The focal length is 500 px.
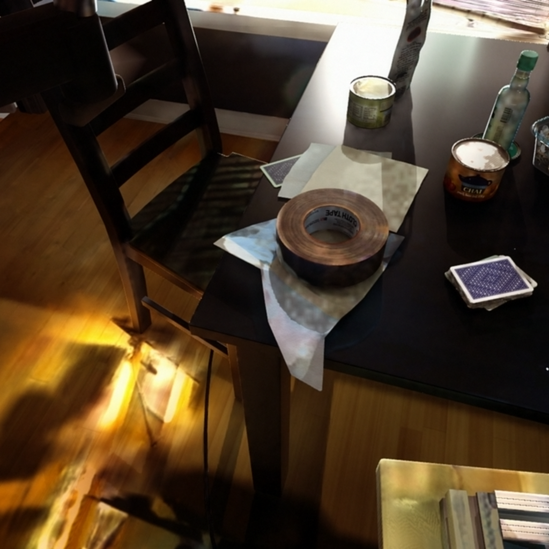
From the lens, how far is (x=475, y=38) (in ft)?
3.81

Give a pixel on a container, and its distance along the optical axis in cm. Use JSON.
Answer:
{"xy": [361, 111], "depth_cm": 90.2}

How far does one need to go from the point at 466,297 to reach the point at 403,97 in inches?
20.44

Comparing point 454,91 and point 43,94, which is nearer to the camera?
point 43,94

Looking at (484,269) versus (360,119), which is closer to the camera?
(484,269)

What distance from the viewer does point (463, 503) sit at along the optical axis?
0.41 metres

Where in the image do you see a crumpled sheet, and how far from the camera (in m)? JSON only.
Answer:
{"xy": [297, 335], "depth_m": 0.608}

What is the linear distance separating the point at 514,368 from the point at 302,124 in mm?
571

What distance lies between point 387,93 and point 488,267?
39.5 cm

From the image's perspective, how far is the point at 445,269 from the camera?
696 millimetres

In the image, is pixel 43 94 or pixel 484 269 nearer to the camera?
pixel 484 269

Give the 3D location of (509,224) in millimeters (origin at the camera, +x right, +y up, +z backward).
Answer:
(355, 75, -753)

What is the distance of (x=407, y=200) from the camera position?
0.79 metres

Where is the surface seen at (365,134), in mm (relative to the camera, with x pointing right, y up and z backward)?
(166, 256, -913)

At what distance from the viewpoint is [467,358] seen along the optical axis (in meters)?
0.60

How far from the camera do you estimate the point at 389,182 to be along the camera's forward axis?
0.81 m

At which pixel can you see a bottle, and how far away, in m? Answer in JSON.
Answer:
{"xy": [502, 113], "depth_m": 0.805}

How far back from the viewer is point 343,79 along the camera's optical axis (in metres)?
1.04

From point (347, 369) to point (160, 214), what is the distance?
75.1cm

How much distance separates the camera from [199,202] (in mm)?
1236
